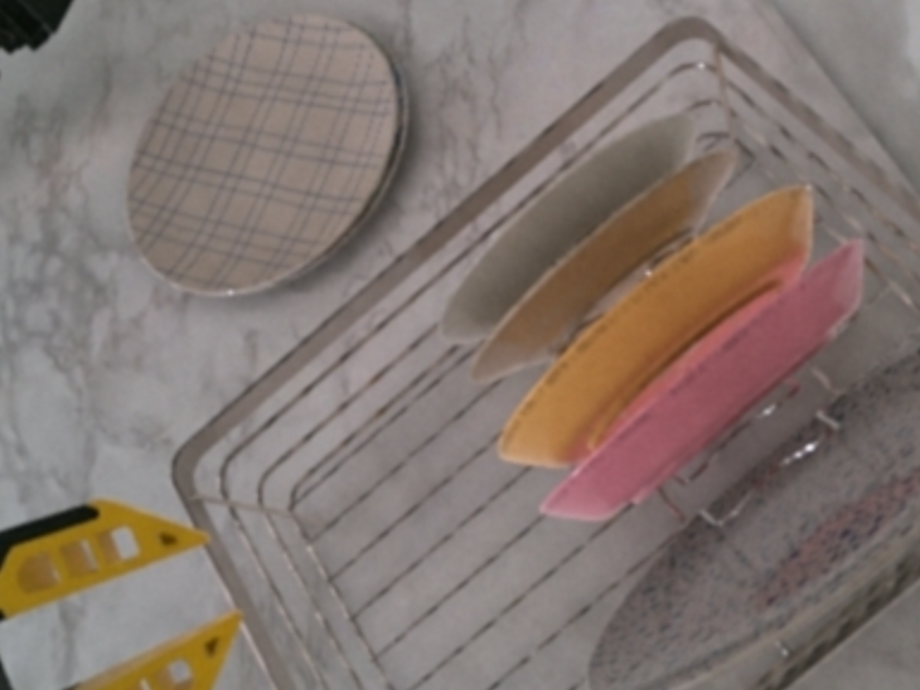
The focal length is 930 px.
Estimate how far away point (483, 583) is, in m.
0.569
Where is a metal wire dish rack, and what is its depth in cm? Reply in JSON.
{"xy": [290, 364], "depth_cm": 52.6}
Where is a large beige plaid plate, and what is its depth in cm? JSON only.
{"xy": [223, 139], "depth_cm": 74.0}
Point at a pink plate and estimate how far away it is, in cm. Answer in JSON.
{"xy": [636, 466], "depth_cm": 37.3}
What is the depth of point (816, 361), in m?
0.546
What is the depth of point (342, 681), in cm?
57.8
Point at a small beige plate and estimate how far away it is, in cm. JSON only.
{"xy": [546, 302], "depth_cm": 42.4}
